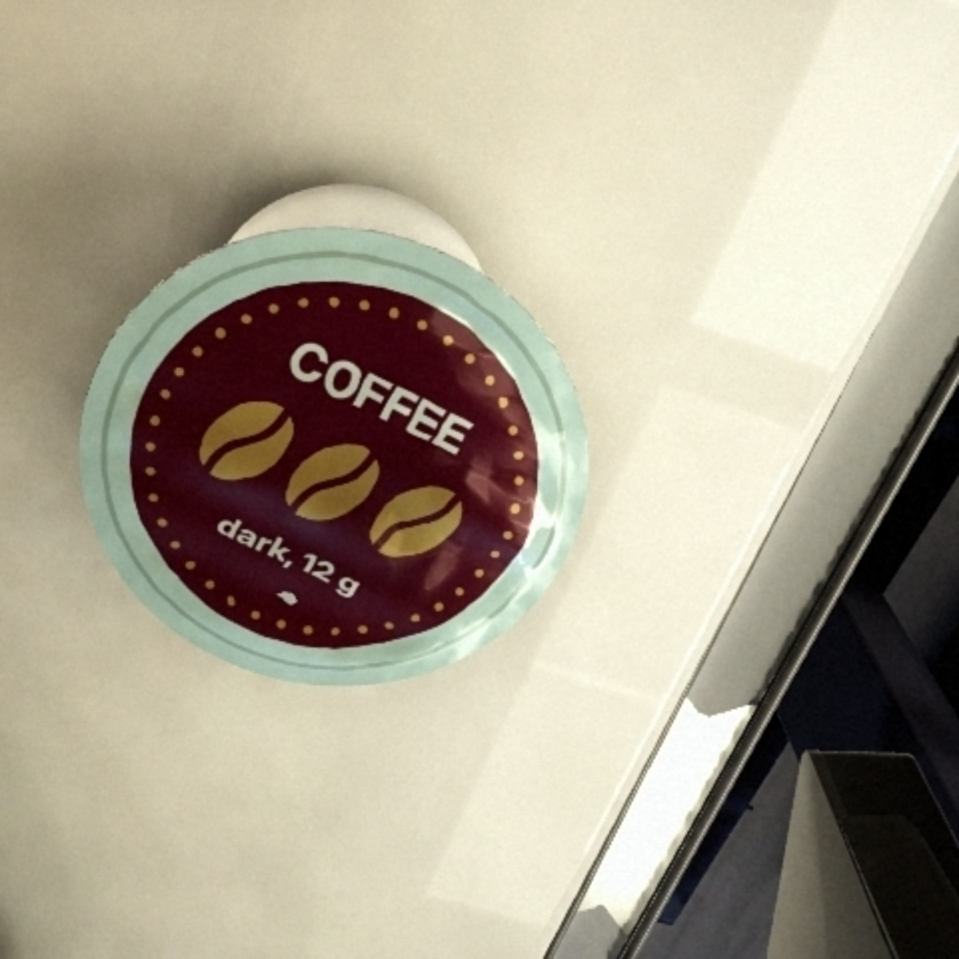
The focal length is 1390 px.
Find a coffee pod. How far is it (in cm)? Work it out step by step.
Position in the image: (302, 508)
Opposite edges: (140, 601), (527, 311)
Size in the image = sqrt((527 - 140)**2 + (601 - 311)**2) = 484 px
True size ~ 5.0 cm
Depth = focal length * true size / size in the image = 1390 * 5.0 / 484 = 14.4 cm
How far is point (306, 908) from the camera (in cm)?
22.5
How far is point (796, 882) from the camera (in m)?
0.098
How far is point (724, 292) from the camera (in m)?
0.179
